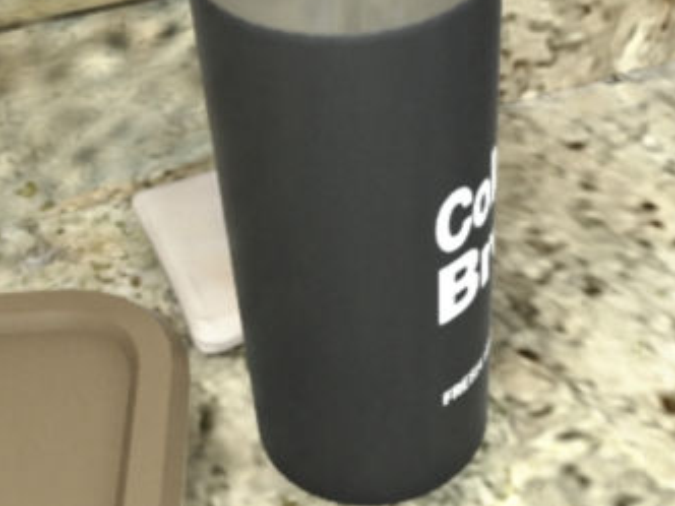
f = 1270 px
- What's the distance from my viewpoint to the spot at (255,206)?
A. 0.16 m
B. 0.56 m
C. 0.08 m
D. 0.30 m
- D
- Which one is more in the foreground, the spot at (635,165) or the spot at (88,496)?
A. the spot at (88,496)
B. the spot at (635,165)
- A
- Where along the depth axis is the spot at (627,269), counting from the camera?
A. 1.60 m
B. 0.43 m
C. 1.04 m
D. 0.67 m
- B
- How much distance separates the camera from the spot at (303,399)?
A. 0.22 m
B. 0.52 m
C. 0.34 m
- C
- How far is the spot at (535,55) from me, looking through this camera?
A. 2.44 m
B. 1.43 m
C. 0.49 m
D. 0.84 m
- C
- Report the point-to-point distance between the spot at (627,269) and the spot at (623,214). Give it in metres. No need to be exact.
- 0.03 m
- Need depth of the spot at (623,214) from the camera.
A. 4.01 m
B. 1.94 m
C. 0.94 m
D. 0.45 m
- D
